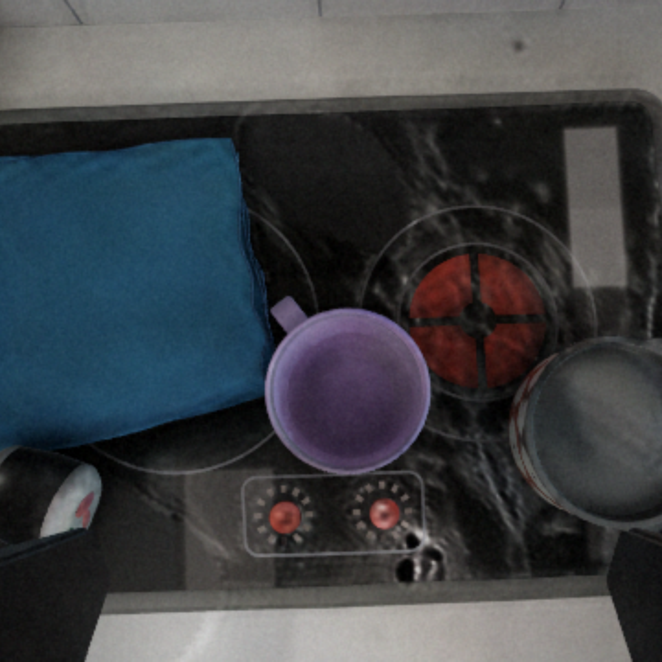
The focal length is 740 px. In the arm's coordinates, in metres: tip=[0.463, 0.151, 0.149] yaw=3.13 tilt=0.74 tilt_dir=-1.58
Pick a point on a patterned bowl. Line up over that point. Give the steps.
Patterned bowl: pixel (519, 401)
Spot straight below the gripper: (362, 477)
Gap right in the image: about 0.056 m
Gap up in the image: about 0.028 m
Image right, in the arm's axes = (cos(yaw), sin(yaw)) = (cos(3.13), sin(3.13)) = (-1.000, 0.012)
Image up, in the arm's axes = (-sin(yaw), cos(yaw)) = (-0.012, -1.000)
Move = gap right * image right + gap up * image up = 0.056 * (-1.000, 0.012) + 0.028 * (-0.012, -1.000) = (-0.056, -0.027) m
Target = tip + move = (0.463, 0.151) + (-0.056, -0.027) = (0.407, 0.124) m
Length of the move = sqrt((-0.056)^2 + (-0.027)^2) = 0.062 m
Lined up already (within 0.02 m)? 0.062 >= 0.02, so no
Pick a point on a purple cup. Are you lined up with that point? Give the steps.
Purple cup: pixel (330, 394)
Spot straight below the gripper: (362, 477)
Gap right in the image: about -0.011 m
Gap up in the image: about 0.031 m
Image right, in the arm's axes = (cos(yaw), sin(yaw)) = (cos(3.13), sin(3.13)) = (-1.000, 0.012)
Image up, in the arm's axes = (-sin(yaw), cos(yaw)) = (-0.012, -1.000)
Move = gap right * image right + gap up * image up = -0.011 * (-1.000, 0.012) + 0.031 * (-0.012, -1.000) = (0.011, -0.031) m
Target = tip + move = (0.463, 0.151) + (0.011, -0.031) = (0.474, 0.120) m
Length of the move = sqrt(0.011^2 + (-0.031)^2) = 0.033 m
Lined up (within 0.02 m)? 0.033 >= 0.02, so no
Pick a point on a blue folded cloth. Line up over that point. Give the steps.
Blue folded cloth: pixel (59, 263)
Spot straight below the gripper: (362, 477)
Gap right in the image: about -0.113 m
Gap up in the image: about 0.080 m
Image right, in the arm's axes = (cos(yaw), sin(yaw)) = (cos(3.13), sin(3.13)) = (-1.000, 0.012)
Image up, in the arm's axes = (-sin(yaw), cos(yaw)) = (-0.012, -1.000)
Move = gap right * image right + gap up * image up = -0.113 * (-1.000, 0.012) + 0.080 * (-0.012, -1.000) = (0.112, -0.081) m
Target = tip + move = (0.463, 0.151) + (0.112, -0.081) = (0.575, 0.070) m
Length of the move = sqrt(0.112^2 + (-0.081)^2) = 0.138 m
Lined up already (within 0.02 m)? 0.138 >= 0.02, so no
